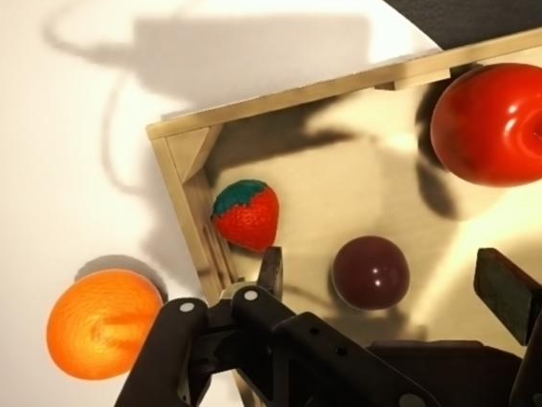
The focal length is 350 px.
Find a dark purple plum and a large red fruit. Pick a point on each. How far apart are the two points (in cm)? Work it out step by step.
Dark purple plum: pixel (380, 266), depth ≈ 22.1 cm
Large red fruit: pixel (482, 115), depth ≈ 18.0 cm
Offset across the image ≈ 9.8 cm
Depth offset = 22.1 − 18.0 = 4.1 cm
Distance = √(offset across the image² + depth offset²) = √(9.8² + 4.1²) = 10.6 cm
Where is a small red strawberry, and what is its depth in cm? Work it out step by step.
Pixel: (251, 207)
Edges: (240, 245), (251, 179)
Size in the image = √((251 − 240)² + (245 − 179)²) = 67 px
Physical size ≈ 4.4 cm
Distance = focal length × physical size / size in the image = 350 × 4.4 / 67 = 23.0 cm
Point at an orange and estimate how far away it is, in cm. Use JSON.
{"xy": [100, 323], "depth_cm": 21.3}
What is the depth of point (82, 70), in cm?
23.4
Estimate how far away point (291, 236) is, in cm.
26.3
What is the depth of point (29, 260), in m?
0.27
